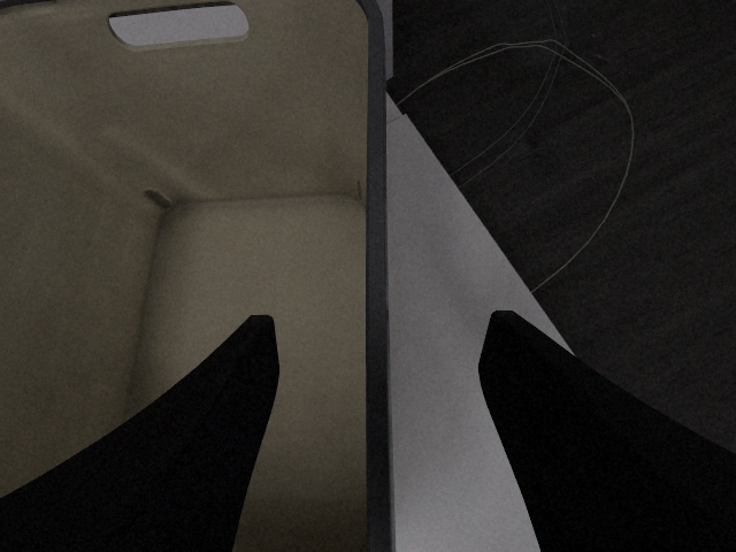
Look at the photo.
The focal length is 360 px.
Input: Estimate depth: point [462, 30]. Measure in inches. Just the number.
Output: 56
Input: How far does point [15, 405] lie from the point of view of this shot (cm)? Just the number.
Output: 23
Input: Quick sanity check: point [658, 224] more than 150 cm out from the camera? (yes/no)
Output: no
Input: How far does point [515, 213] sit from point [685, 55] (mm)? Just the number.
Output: 883
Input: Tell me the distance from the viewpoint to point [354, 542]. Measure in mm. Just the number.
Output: 281
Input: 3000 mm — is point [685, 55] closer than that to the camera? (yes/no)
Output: yes
